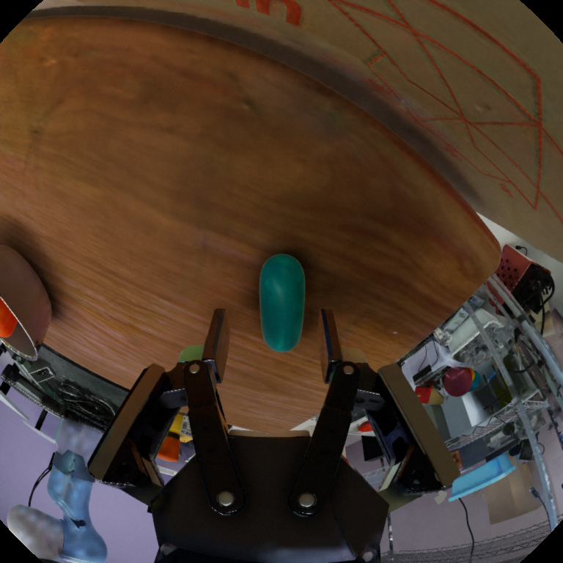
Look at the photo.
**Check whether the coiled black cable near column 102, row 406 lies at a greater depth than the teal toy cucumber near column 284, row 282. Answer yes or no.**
Yes

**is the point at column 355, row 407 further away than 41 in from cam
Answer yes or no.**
Yes

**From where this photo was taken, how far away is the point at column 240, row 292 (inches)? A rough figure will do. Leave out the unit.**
6

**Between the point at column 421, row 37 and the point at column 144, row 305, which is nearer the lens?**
point at column 421, row 37

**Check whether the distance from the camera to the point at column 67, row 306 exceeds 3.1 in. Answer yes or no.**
Yes

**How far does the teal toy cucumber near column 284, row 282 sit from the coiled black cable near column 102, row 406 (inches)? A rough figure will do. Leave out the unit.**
20

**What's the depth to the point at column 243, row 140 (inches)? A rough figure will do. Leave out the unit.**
4

